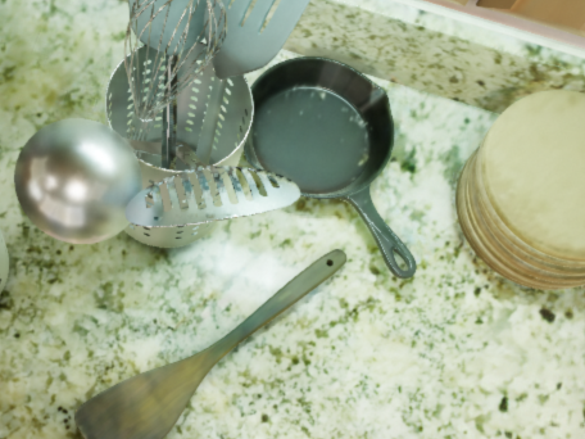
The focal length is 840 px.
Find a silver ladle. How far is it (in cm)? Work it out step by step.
Pixel: (98, 184)
Edges: (61, 240), (100, 123)
Size in the image = sqrt((100 - 61)^2 + (240 - 123)^2) = 123 px
Real size: about 8.7 cm
Distance from the camera = focal length * real size / size in the image = 840 * 8.7 / 123 = 59.4 cm
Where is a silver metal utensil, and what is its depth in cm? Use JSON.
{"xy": [140, 116], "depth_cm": 71.8}
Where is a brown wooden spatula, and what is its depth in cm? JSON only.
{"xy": [134, 412], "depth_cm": 77.3}
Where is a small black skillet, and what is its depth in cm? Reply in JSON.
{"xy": [308, 109], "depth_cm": 88.2}
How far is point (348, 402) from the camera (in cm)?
80.5
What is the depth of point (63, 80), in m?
0.872
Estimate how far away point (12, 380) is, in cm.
78.3
